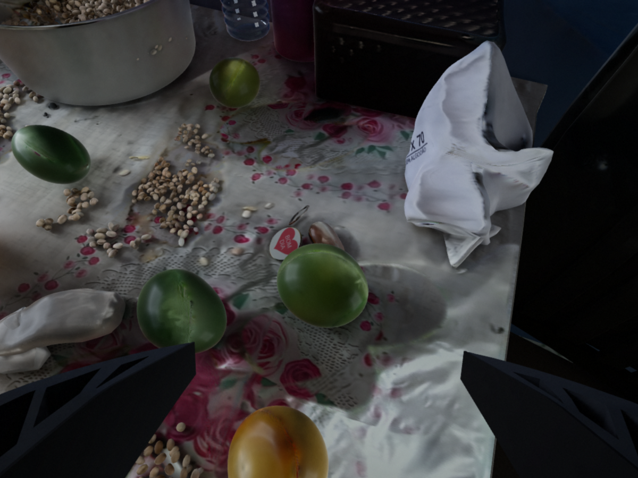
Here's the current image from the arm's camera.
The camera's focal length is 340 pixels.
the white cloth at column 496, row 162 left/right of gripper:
right
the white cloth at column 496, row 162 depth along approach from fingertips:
281 millimetres
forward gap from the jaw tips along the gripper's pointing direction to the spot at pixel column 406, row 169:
311 millimetres
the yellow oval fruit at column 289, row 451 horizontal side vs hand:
left
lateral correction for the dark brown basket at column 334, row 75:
right
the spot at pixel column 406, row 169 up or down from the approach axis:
up
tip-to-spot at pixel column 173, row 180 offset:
left 179 millimetres, up 68 millimetres, forward 308 millimetres
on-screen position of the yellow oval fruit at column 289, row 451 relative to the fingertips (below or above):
below
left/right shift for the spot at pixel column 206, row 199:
left 136 millimetres
